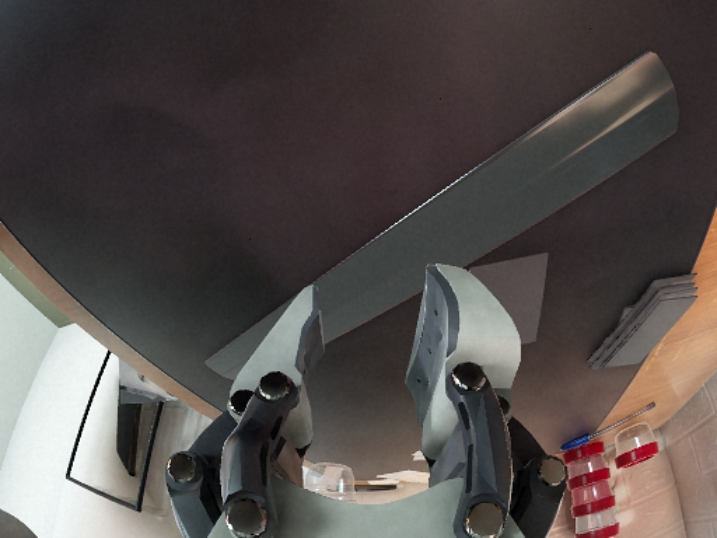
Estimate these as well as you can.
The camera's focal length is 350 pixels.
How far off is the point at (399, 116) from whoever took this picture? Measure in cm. approx. 10.6 cm
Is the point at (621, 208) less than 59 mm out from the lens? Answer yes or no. no
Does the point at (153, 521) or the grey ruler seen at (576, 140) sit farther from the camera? the point at (153, 521)
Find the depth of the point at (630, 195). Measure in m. approx. 0.118 m
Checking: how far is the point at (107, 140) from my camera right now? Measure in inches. approx. 4.3 in
